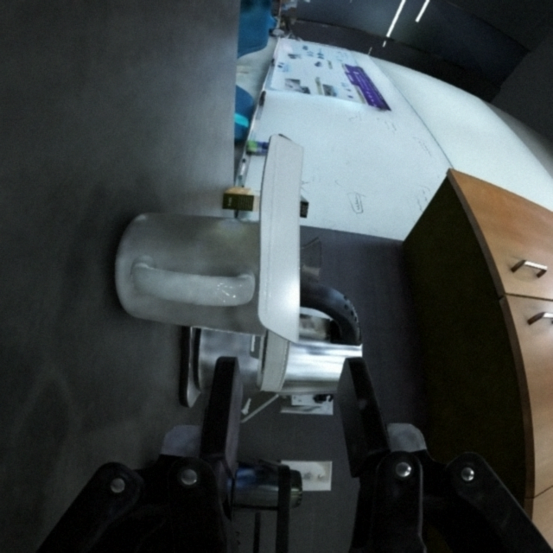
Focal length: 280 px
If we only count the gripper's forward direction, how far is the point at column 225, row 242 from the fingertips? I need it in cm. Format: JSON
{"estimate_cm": 7.3}
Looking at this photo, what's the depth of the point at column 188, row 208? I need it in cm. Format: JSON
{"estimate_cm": 30.4}
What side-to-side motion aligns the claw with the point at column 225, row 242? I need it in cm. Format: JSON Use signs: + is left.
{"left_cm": 3.3}
